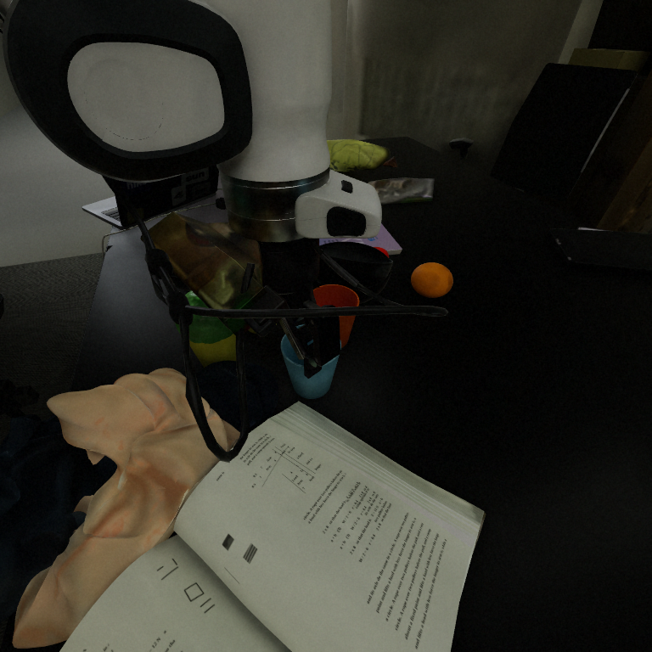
Of the peach cloth at (x=115, y=531) and the spot at (x=492, y=412), the more remote from the camera is the spot at (x=492, y=412).
As far as I can tell, the round orange fruit at (x=427, y=273) is 594 millimeters from the camera.
The 3D distance between the black rectangular panel at (x=556, y=129) and the peach cloth at (x=115, y=531) comes to 2025 millimeters.
The segment joining the round orange fruit at (x=427, y=273) and the small snack packet at (x=407, y=186) has a length of 516 millimeters.
Measured from the camera, the black rectangular panel at (x=556, y=129) is 1475 millimeters away.
The distance between the lens and the spot at (x=400, y=231) is 833 millimeters.
